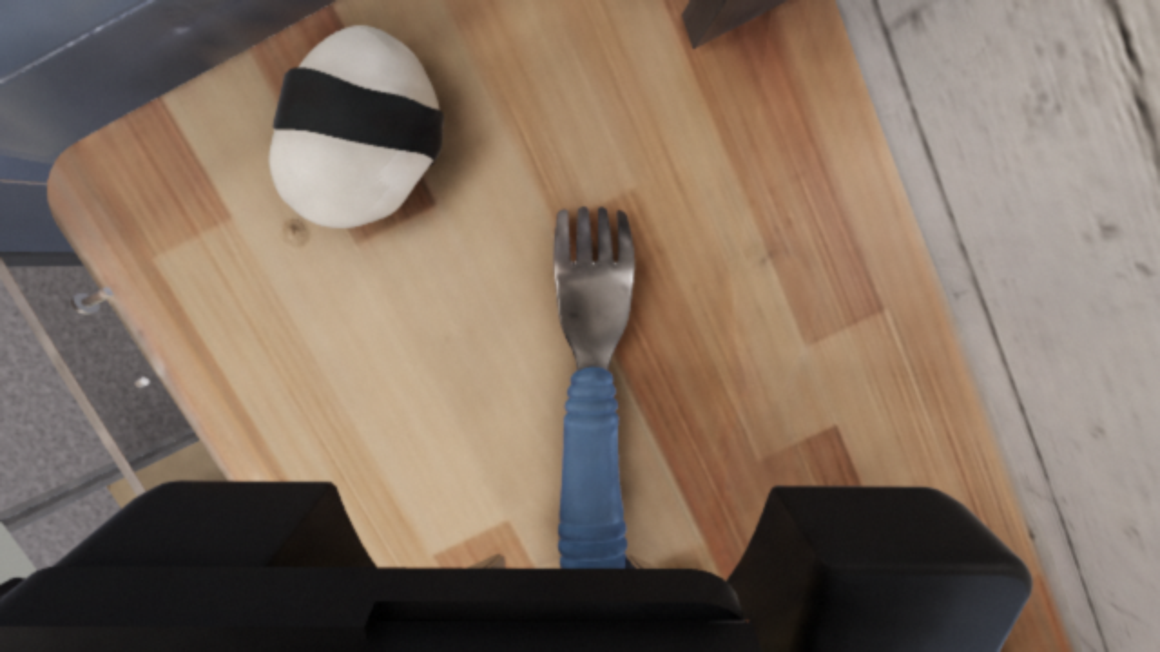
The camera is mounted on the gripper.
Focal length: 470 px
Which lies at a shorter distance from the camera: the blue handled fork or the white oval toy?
the white oval toy
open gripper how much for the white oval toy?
approximately 2.1 inches
